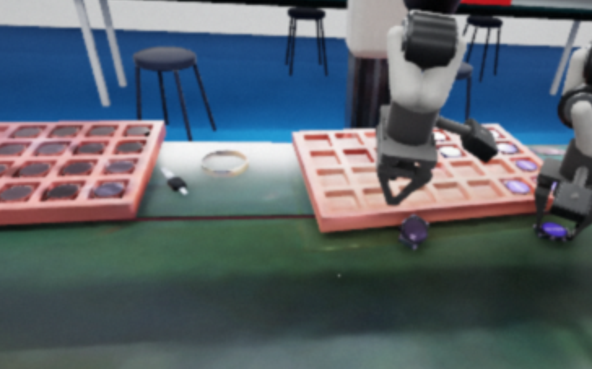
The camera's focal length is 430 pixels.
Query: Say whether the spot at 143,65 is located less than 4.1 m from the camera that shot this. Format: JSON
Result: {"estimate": true}
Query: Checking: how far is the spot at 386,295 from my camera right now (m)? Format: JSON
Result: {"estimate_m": 0.527}
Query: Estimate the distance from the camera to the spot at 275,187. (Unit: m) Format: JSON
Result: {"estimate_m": 0.735}
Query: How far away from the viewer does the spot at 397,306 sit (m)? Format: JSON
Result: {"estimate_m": 0.510}
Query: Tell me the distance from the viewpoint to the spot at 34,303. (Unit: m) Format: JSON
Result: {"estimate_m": 0.532}
